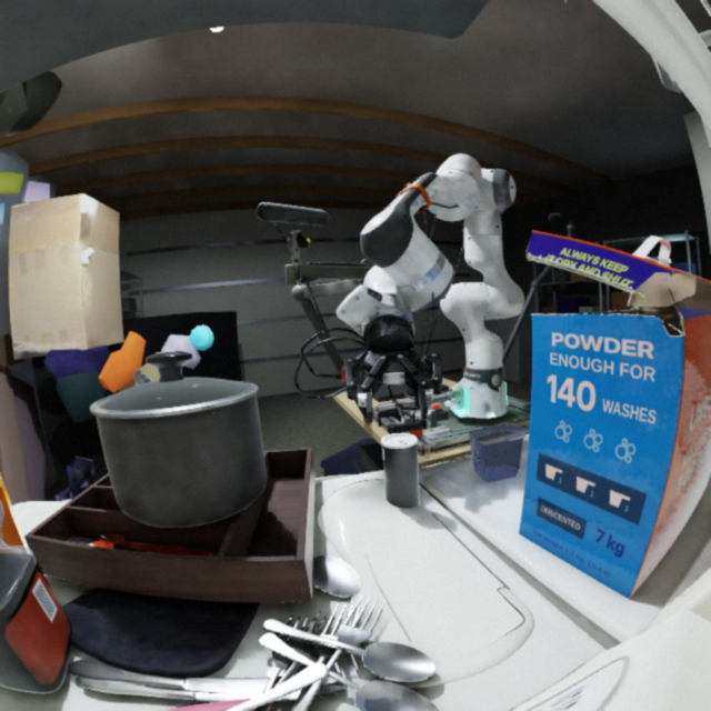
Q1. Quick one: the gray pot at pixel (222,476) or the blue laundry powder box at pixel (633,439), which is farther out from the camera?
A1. The gray pot is the more distant one.

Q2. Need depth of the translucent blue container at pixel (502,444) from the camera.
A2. 0.469m from the camera.

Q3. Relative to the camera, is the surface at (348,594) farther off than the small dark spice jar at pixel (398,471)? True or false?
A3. false

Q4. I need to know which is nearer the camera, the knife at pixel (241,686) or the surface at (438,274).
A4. The knife at pixel (241,686), it seems.

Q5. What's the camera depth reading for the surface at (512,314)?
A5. 0.977m.

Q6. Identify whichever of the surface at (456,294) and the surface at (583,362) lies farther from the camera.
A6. The farther one is the surface at (456,294).

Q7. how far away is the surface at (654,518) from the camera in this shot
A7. 0.198m or so.

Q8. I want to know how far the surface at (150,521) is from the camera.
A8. The surface at (150,521) sits about 0.286m away.

